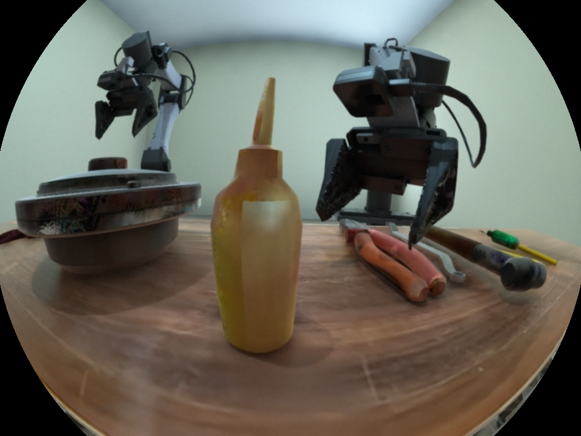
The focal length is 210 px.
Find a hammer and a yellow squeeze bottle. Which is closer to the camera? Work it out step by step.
Hammer: at (494, 259), depth ≈ 12.0 cm
Yellow squeeze bottle: at (249, 255), depth ≈ 6.5 cm
Comparison: 6.5 < 12.0
Closer: yellow squeeze bottle
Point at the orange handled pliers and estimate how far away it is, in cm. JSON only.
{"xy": [397, 276], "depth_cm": 13.0}
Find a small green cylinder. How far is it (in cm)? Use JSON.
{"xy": [504, 237], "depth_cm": 19.9}
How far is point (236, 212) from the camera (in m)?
0.07
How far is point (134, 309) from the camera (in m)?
0.09
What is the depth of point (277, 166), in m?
0.07
